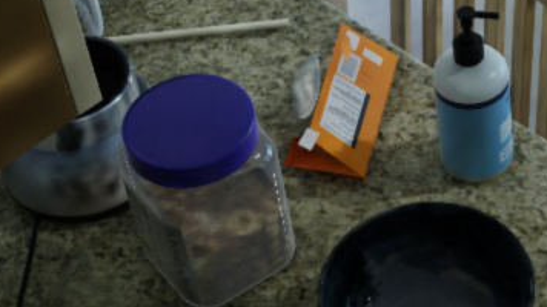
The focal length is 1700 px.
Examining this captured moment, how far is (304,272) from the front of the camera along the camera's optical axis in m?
1.530

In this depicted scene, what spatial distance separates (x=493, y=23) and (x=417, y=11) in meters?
0.435

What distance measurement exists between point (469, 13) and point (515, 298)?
9.77 inches

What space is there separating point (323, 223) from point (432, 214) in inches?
5.06

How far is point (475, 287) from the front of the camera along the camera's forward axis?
4.843 feet

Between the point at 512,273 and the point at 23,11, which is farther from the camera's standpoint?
the point at 512,273

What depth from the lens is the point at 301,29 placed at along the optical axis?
1756 millimetres

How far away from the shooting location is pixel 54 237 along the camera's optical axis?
1.603 meters

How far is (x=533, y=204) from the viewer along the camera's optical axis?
1547mm

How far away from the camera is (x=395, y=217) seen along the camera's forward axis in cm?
147.9

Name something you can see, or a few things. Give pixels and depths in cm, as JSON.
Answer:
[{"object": "jar", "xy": [245, 215], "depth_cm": 145.8}, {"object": "dark blue bowl", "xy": [391, 300], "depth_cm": 148.3}, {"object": "orange packet", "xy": [337, 135], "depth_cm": 160.4}, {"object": "soap pump bottle", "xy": [474, 155], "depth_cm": 154.7}]

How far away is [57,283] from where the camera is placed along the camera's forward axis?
5.128 ft

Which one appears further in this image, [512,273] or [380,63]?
[380,63]

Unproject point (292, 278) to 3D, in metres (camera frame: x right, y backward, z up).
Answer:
(0.017, -1.527, -0.112)

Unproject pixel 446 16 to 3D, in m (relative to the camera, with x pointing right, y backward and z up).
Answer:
(0.233, -2.292, 0.185)

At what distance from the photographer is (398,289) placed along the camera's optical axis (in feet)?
4.885

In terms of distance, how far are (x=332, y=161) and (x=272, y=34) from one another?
0.213 metres
